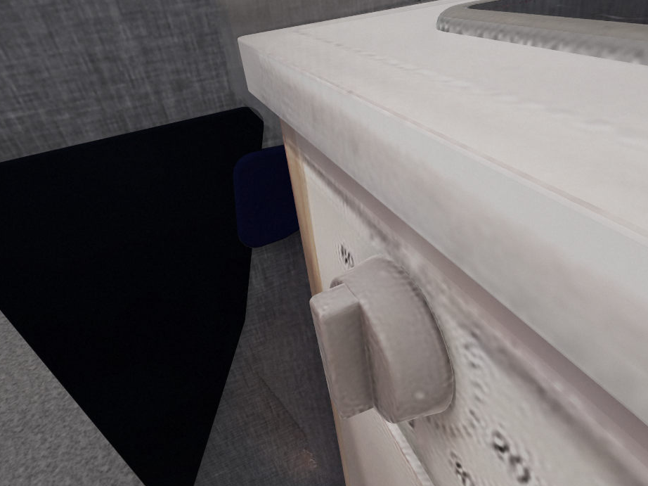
1. What is the distance between the camera and the point at (242, 305)?
306 millimeters
2. Camera distance of the oven knob near (360, 330)?
95 millimeters
3. Can you tell me whether the point at (145, 243) or the point at (181, 357) is closer to the camera?
The point at (145, 243)
4. Along the viewing direction, how far away is the point at (90, 382)?
288 millimeters
